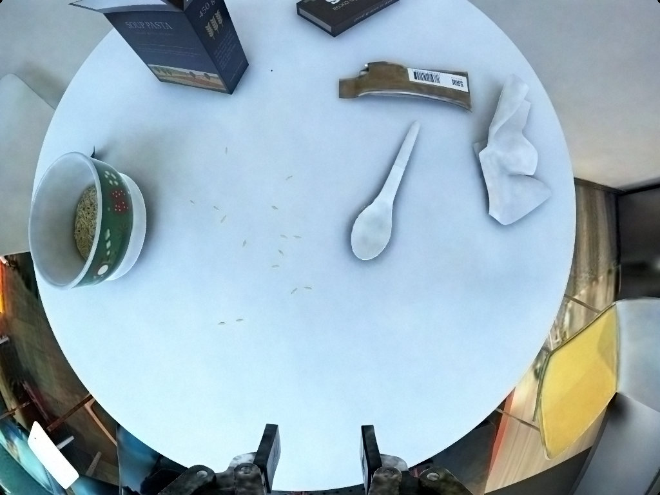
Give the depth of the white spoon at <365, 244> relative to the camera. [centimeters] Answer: Roughly 24.7 cm.
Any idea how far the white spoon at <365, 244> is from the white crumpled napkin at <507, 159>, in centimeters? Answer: Close to 17.5 cm.
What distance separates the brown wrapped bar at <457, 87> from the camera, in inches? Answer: Looks like 9.5 in.
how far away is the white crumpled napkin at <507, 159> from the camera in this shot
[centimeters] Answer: Around 24.1 cm.
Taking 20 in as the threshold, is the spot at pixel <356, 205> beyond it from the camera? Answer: no
